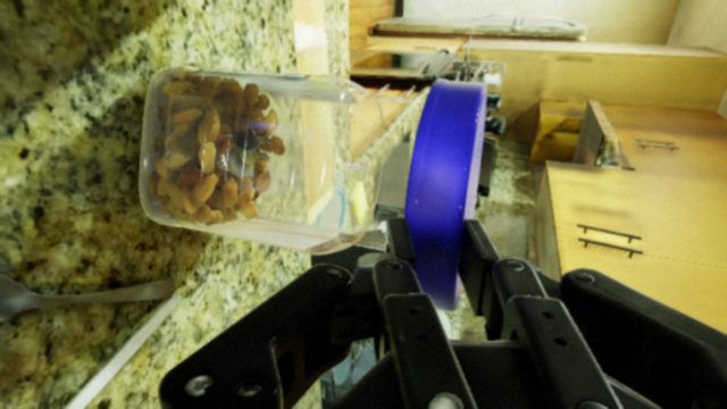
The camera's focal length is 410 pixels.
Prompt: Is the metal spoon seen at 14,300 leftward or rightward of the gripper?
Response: Left.

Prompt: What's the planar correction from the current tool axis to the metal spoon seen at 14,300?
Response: Left: 210 millimeters, then down: 49 millimeters.

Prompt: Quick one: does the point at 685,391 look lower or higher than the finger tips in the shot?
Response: Lower.

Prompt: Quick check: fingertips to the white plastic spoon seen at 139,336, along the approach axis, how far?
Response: 90 millimeters.

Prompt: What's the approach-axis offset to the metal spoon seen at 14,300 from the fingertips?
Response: 26 millimeters.

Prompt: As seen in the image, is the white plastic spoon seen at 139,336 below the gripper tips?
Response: Yes.

